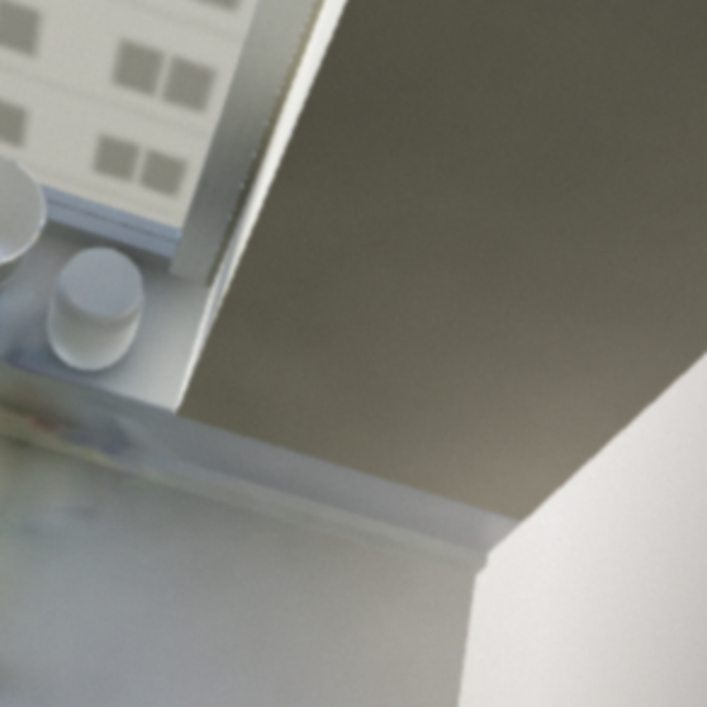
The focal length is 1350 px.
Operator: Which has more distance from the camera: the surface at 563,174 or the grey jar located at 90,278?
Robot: grey jar located at 90,278
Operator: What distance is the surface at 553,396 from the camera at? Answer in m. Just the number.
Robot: 1.4
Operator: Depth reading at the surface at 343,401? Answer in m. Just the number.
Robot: 1.5
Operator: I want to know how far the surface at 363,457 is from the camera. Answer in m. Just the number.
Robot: 1.6
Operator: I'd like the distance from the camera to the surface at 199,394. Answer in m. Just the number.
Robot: 1.6
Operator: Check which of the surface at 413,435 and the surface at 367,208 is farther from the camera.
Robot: surface at 413,435
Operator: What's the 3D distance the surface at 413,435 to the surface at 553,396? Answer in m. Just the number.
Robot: 0.2
